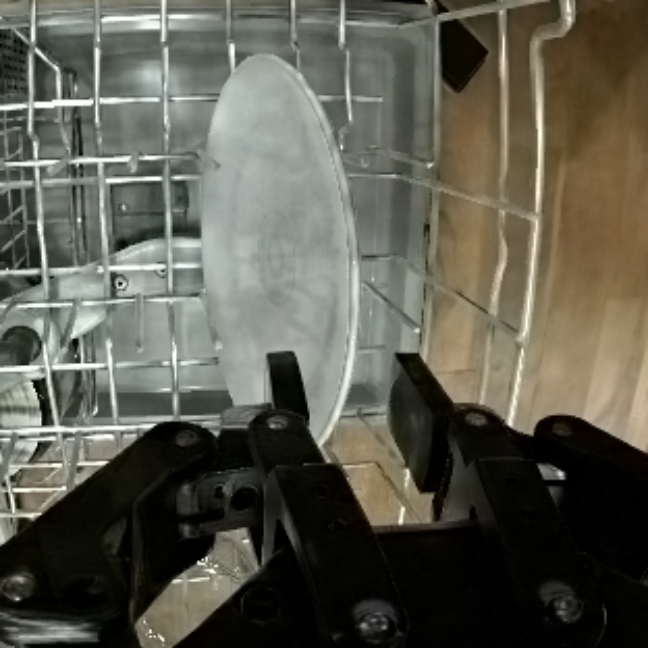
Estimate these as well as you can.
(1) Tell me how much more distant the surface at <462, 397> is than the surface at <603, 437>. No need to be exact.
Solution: The surface at <462, 397> sits 108 cm further back.
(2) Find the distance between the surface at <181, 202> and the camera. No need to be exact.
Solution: It's about 75 cm away.
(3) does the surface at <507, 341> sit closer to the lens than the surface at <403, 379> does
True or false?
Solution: False.
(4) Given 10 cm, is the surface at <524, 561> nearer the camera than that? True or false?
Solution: True.
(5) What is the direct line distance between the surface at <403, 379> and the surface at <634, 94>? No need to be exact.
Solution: Somewhere around 120 cm.
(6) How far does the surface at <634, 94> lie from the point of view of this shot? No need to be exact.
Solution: Maybe 109 cm.
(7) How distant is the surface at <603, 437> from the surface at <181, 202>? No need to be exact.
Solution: ~69 cm
